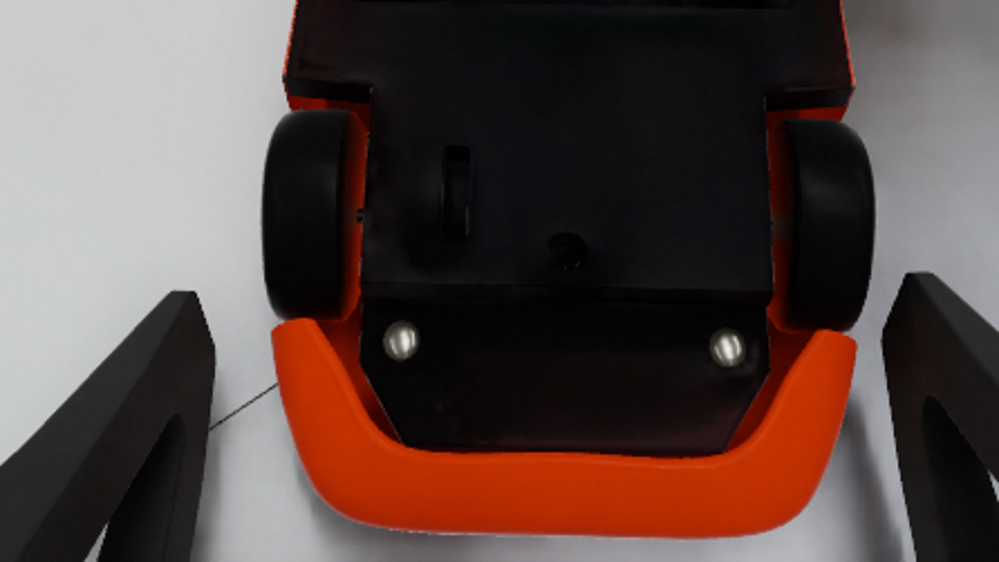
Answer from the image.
the point at (99, 175) lateral position vs fingertips:
7.1 cm to the left.
the point at (1, 225) L/R of the jaws:
Left.
the point at (1, 225) along-axis offset from the gripper tips:
2.8 cm.
lateral correction for the point at (693, 151):
1.7 cm to the right.
approach-axis distance from the jaw tips to the point at (99, 175):
3.5 cm.
gripper advance to level with the point at (693, 151):
1.0 cm.
